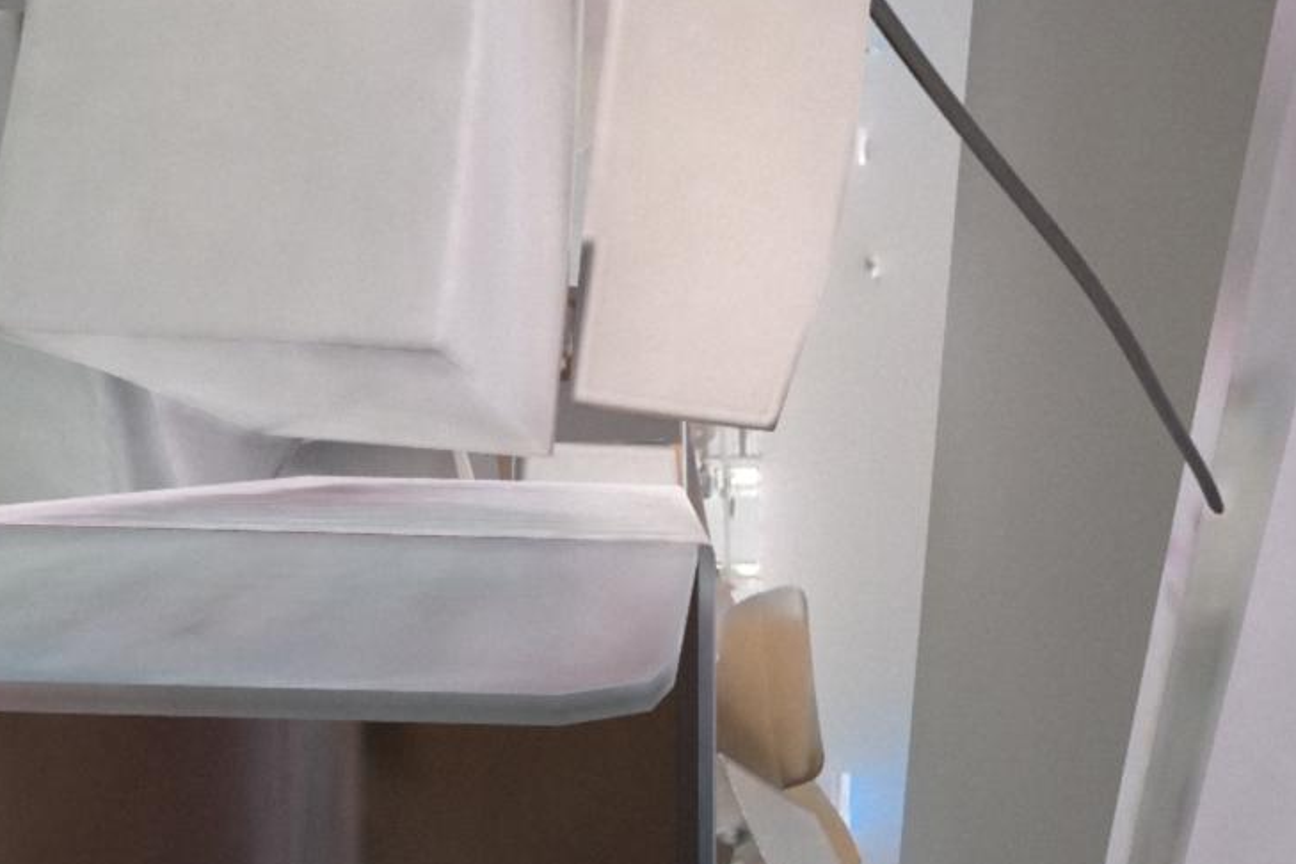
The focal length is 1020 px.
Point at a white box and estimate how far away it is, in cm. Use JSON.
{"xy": [342, 191], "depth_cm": 16.4}
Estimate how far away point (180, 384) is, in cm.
21.2
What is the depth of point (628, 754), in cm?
18.2
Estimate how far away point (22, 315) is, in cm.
16.4
